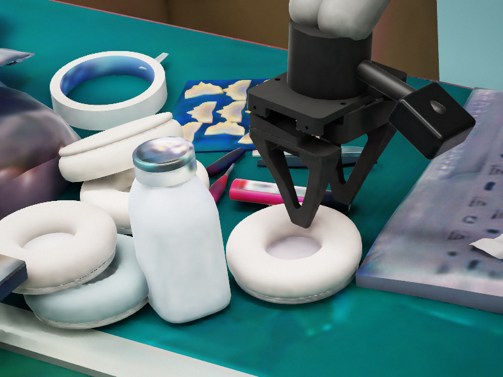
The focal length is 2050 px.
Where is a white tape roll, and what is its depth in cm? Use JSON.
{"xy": [100, 67], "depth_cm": 166.8}
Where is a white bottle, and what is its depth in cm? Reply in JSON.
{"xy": [159, 229], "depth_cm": 135.0}
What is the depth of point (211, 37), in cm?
171.2
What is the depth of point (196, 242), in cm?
136.1
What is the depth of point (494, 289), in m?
1.364
